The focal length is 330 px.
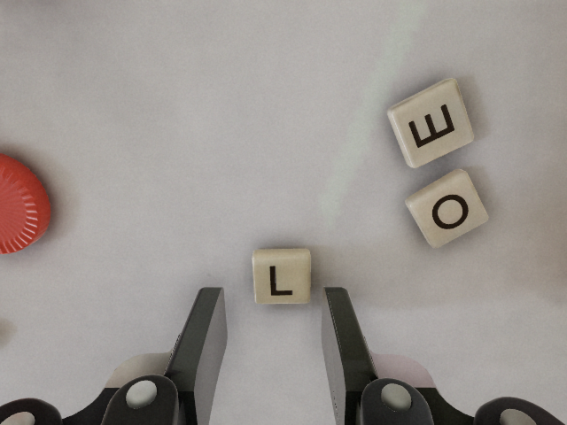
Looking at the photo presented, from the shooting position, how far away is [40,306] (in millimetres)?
120

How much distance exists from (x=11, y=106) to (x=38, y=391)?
0.364ft

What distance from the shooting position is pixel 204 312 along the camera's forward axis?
0.288ft

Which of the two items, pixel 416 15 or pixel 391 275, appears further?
pixel 391 275

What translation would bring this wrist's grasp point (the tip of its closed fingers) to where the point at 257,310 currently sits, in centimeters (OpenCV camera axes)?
(-0.7, 0.4, 1.4)

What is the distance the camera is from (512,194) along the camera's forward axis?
105 mm

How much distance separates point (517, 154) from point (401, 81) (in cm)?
4.3

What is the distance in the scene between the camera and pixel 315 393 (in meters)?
0.133

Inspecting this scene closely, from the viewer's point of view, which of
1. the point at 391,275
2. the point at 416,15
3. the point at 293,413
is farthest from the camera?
the point at 293,413

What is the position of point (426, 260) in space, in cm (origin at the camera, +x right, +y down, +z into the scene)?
(4.9, 1.7, 11.3)

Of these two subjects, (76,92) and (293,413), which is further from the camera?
(293,413)

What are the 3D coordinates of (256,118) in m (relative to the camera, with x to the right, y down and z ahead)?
(-0.008, -0.028, 0.097)

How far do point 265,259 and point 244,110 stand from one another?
4.7cm

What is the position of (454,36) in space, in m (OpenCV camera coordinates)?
(0.046, -0.048, 0.090)

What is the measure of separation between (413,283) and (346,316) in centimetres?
4.2

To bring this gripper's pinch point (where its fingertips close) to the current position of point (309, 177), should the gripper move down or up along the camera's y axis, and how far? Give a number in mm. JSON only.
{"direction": "up", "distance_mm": 43}

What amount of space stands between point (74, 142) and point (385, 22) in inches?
3.77

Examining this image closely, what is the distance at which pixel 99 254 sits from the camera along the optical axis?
0.112 metres

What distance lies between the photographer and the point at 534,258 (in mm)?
113

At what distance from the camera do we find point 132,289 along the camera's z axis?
0.117m

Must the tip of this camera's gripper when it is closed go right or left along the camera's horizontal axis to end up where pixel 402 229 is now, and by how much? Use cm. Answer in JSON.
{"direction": "right", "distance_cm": 4.2}

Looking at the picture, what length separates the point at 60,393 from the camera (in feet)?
0.438

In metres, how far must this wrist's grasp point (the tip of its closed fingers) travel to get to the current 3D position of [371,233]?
0.040

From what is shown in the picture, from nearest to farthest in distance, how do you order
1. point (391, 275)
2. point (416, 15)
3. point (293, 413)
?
point (416, 15), point (391, 275), point (293, 413)

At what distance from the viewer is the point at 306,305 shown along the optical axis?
0.392ft

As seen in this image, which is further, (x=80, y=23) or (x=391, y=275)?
(x=391, y=275)

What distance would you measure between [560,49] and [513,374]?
0.117m
